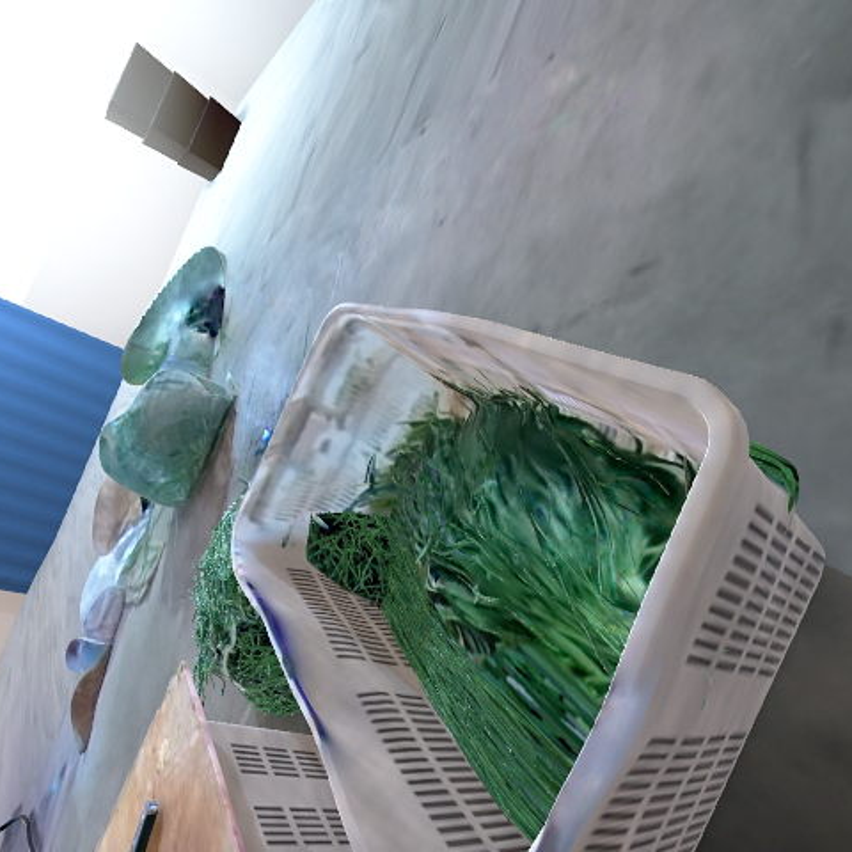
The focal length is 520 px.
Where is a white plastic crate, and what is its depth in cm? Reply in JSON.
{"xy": [362, 737], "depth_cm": 58.1}
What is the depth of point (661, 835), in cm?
45.3
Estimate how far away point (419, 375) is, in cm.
95.4
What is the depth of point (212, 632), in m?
1.081
